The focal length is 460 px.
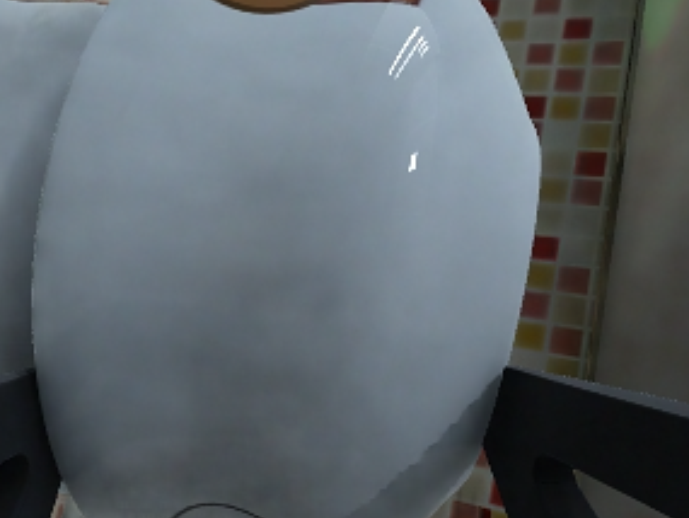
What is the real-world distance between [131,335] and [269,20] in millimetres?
45

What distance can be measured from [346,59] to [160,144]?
0.98 inches

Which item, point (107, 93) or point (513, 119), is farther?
point (513, 119)

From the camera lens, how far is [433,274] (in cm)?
5.9

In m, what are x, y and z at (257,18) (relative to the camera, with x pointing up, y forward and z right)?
(0.031, 0.067, -0.013)

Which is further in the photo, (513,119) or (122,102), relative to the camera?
(513,119)

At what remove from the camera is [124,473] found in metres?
0.058

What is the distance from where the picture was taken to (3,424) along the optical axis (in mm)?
47

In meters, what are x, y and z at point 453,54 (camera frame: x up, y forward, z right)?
(0.025, 0.068, 0.012)

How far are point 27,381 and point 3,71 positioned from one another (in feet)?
0.180

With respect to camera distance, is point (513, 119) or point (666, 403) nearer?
point (666, 403)

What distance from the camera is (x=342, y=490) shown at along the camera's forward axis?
0.057 metres

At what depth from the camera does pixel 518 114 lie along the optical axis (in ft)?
0.268

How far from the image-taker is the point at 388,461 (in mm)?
59

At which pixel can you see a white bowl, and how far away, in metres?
[257,216], 0.055 metres

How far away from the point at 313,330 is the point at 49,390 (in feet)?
0.121

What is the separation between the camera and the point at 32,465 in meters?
0.053

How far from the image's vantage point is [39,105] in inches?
2.92
